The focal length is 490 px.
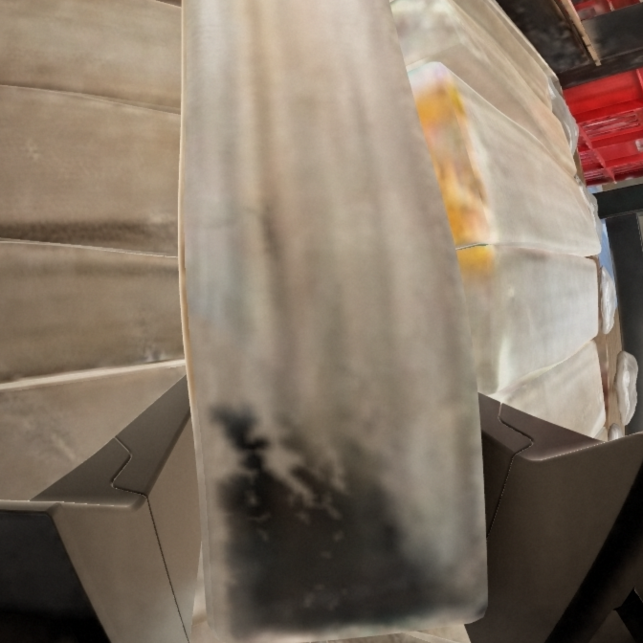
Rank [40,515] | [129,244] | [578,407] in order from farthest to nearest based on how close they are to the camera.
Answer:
[578,407] > [129,244] > [40,515]

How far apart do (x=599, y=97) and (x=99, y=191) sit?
1.442 ft

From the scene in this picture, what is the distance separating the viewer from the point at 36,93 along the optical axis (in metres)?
0.123

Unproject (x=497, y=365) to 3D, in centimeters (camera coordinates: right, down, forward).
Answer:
(5.3, 1.3, 14.2)

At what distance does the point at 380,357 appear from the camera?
0.064 metres

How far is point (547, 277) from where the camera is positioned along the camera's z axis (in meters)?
0.184

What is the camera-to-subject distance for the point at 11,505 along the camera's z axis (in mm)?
31

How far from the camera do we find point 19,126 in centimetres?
11.9

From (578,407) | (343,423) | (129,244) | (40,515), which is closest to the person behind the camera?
(40,515)

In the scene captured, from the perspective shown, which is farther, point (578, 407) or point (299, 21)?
point (578, 407)

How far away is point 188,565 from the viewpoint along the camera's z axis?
0.074m

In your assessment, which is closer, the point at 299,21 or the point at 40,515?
the point at 40,515

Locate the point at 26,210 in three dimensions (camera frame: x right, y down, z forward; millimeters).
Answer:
(-84, -33, 121)

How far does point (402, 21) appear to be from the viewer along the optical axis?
15.3cm

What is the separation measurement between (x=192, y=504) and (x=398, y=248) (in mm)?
55

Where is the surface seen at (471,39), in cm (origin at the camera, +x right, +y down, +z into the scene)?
(5.6, -9.9, 15.0)

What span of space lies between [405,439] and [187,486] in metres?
0.038

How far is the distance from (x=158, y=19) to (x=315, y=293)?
0.526ft

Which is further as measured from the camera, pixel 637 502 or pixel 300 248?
pixel 300 248

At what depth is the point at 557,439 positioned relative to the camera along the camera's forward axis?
66 mm

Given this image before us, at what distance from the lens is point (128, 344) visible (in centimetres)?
15.9

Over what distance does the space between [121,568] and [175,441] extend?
2.7cm

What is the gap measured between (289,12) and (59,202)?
0.092 m
